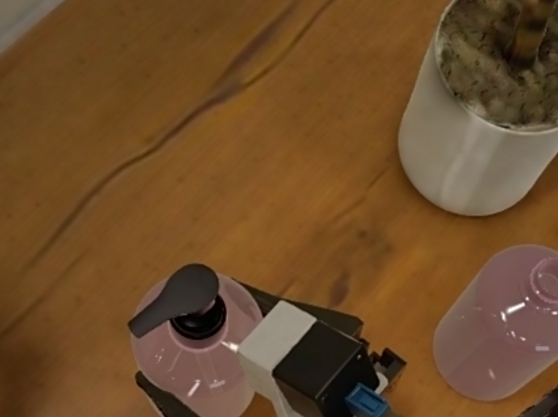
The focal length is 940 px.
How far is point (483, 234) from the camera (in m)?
0.615
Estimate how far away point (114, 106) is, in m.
0.600
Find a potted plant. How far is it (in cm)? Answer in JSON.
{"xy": [490, 66], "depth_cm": 53.2}
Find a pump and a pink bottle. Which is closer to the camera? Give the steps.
Pump: at (198, 315), depth ≈ 41.2 cm
Pink bottle: at (520, 328), depth ≈ 48.0 cm
Comparison: 41.2 < 48.0
Closer: pump
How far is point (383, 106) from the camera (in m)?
0.633
